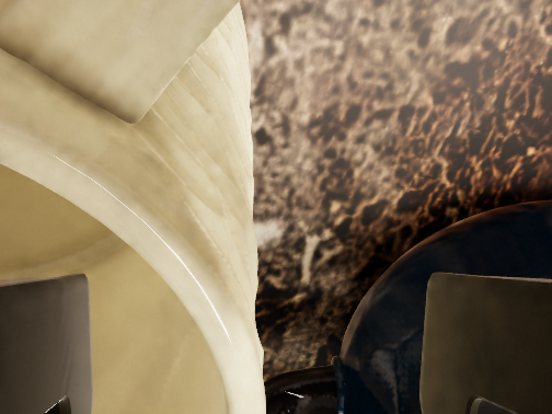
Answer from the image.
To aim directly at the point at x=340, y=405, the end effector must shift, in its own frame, down.
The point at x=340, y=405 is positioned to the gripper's right.
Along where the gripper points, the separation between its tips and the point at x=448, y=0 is 8.0 centimetres.
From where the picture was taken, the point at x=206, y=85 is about 10.2 centimetres away.
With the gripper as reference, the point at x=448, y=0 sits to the right.
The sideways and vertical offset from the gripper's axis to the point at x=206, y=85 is 0.5 centimetres to the left and 2.2 centimetres up.
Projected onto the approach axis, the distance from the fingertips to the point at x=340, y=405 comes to 8.7 centimetres.
